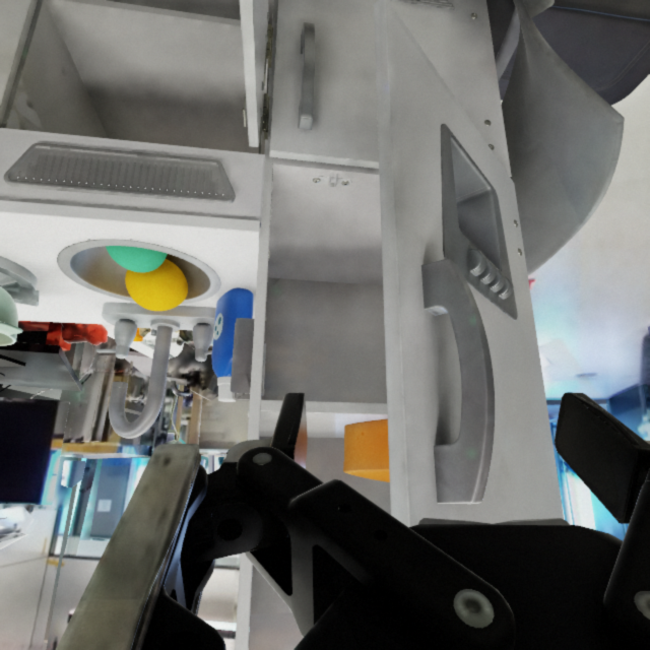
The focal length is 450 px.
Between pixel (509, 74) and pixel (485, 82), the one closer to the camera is pixel (485, 82).
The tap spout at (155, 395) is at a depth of 22 inches.
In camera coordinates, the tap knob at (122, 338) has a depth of 22 inches.
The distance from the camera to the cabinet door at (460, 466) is 8 inches.
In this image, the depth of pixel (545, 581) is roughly 3 inches.
